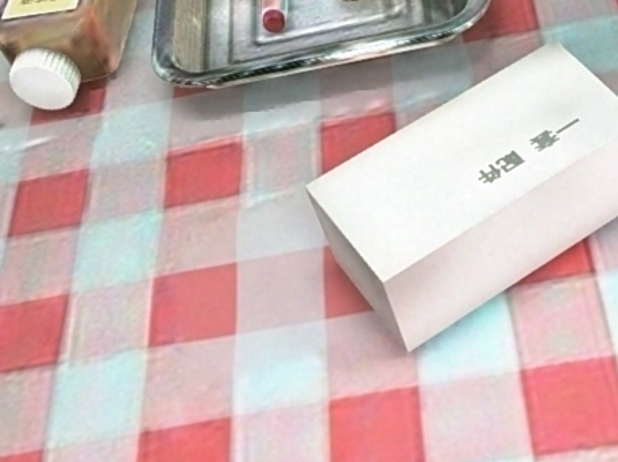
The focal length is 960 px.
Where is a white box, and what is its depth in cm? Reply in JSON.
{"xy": [513, 191], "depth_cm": 37.9}
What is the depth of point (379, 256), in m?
0.372
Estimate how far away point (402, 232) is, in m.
0.376
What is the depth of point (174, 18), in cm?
52.7
